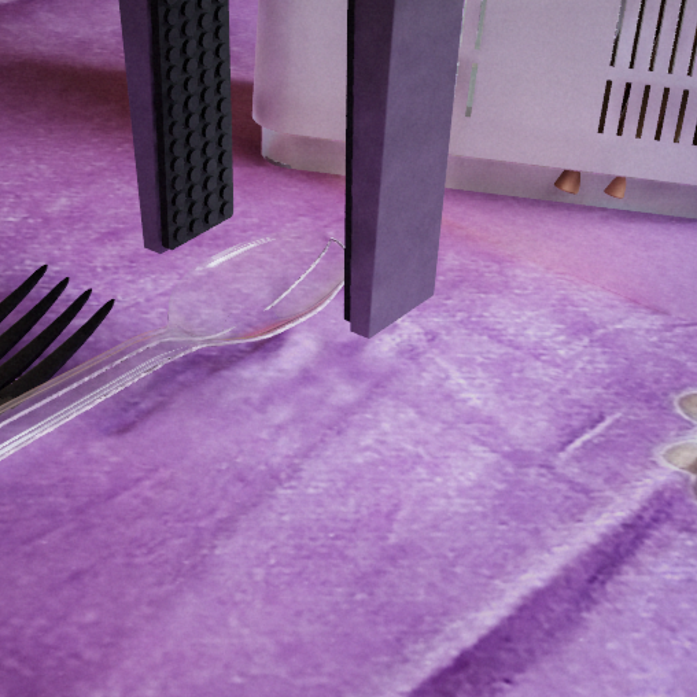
(1) For the black fork near (3, 395) and the point at (92, 269), which is farther from the camera?
Solution: The point at (92, 269).
(2) quick q: the clear plastic spoon near (213, 292) under 70 cm from the cam? Yes or no?
Solution: Yes.
(3) Depth to the point at (272, 452), please.
Solution: ~35.8 cm.
(4) Compute the depth of the point at (515, 339) in camera coordinates.
Solution: ~40.6 cm.
